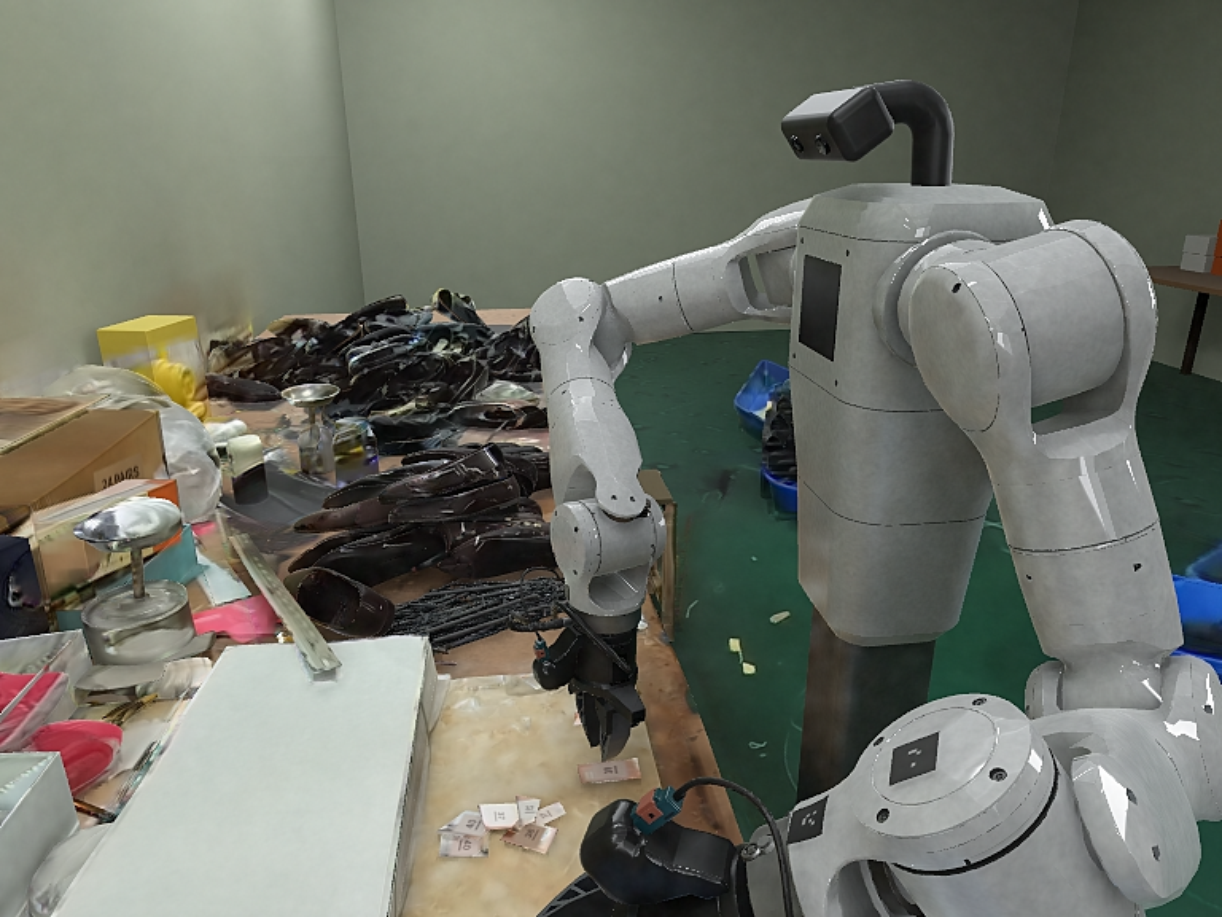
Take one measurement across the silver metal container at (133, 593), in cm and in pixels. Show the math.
Physical size ~ 22.3 cm
Opposite edges: (121, 497), (143, 663)
Size in pixels = sqrt((143 - 121)**2 + (663 - 497)**2) = 167 px
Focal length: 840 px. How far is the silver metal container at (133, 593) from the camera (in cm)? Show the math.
Depth = focal length * physical size / size in pixels = 840 * 22.3 / 167 = 112.2 cm
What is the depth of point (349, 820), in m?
0.798
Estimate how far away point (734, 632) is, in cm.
257.1
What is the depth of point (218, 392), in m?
2.465
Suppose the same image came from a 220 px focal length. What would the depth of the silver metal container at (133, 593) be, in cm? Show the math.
Depth = focal length * physical size / size in pixels = 220 * 22.3 / 167 = 29.4 cm
